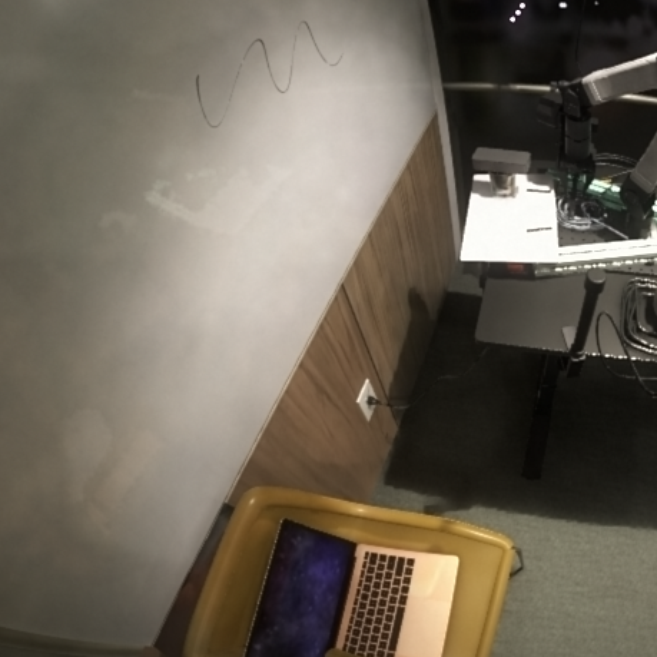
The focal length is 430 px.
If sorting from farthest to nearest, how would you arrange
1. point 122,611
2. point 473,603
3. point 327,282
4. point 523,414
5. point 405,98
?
point 523,414, point 405,98, point 327,282, point 473,603, point 122,611

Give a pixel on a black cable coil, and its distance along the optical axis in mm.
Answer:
(640, 297), 686 mm

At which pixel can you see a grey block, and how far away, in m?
(487, 158), 0.847 m

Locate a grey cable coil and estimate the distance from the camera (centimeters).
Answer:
(587,222), 80.8 centimeters

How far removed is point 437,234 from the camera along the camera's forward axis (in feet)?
5.706

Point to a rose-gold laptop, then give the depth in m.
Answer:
(315,600), 0.697 m

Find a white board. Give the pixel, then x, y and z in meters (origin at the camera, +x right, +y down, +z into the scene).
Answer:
[503,224], at (0.373, -0.221, 0.854)

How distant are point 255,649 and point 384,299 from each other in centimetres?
102.1

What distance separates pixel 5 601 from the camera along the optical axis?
37.9 centimetres

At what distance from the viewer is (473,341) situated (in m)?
1.857

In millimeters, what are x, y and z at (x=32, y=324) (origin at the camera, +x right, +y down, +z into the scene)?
(-335, 3, 412)

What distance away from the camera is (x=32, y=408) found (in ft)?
1.391

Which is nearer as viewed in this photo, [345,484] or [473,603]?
[473,603]

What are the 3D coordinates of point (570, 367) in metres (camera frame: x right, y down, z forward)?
(0.433, 0.078, 0.695)

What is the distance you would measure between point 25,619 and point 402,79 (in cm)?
152.8

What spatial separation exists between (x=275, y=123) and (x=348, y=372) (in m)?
0.700

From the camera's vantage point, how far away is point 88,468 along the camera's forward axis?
0.505 m

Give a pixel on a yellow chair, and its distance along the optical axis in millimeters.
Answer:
(238, 568), 635 millimeters

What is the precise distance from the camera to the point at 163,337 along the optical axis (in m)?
0.598

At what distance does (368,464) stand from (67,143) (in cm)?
135.6

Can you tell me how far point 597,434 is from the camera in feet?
4.671

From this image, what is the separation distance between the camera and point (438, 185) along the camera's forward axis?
1650mm

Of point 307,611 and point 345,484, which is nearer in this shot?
point 307,611
